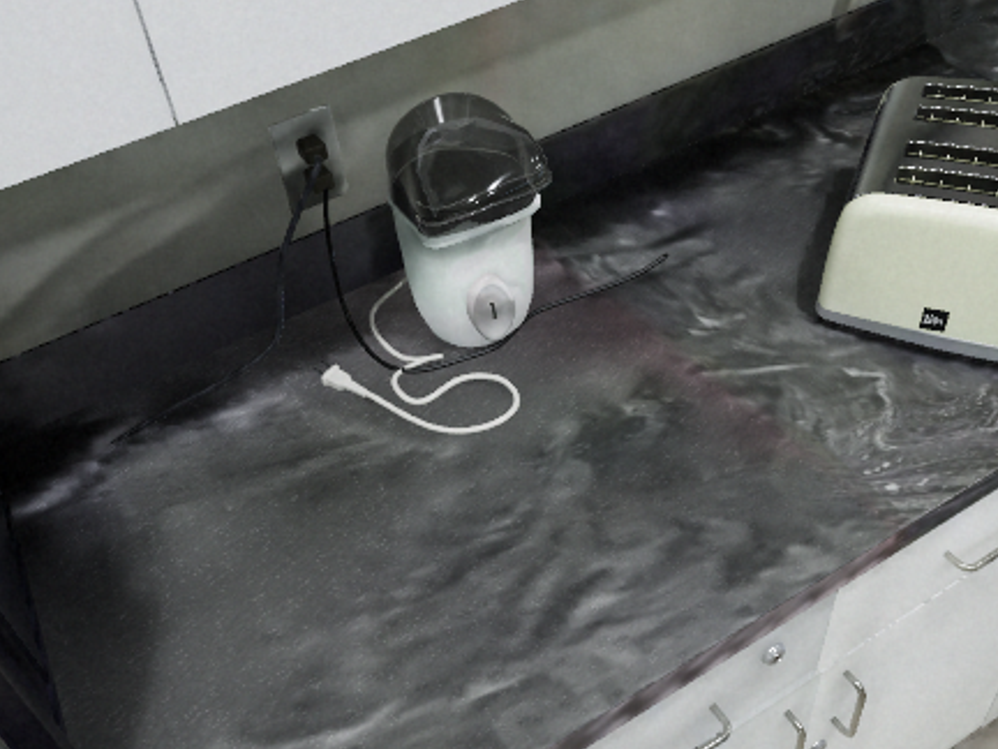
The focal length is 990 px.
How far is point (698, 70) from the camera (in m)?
1.314
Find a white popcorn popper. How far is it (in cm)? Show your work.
Pixel: (465, 297)
Opposite edges: (407, 270), (533, 270)
Size in pixels = 533 − 407 = 126 px
True size ≈ 13.8 cm
Distance from the camera = focal length × true size ÷ size in pixels = 990 × 13.8 ÷ 126 = 108.4 cm
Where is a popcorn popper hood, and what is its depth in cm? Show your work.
Pixel: (437, 179)
Opposite edges: (406, 219), (510, 115)
Size in pixels = √((510 − 406)² + (219 − 115)²) = 147 px
True size ≈ 14.8 cm
Distance from the camera = focal length × true size ÷ size in pixels = 990 × 14.8 ÷ 147 = 99.7 cm
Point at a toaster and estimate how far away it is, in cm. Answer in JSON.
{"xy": [955, 181], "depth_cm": 97.1}
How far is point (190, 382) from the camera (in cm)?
114.2
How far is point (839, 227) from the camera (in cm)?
99.8
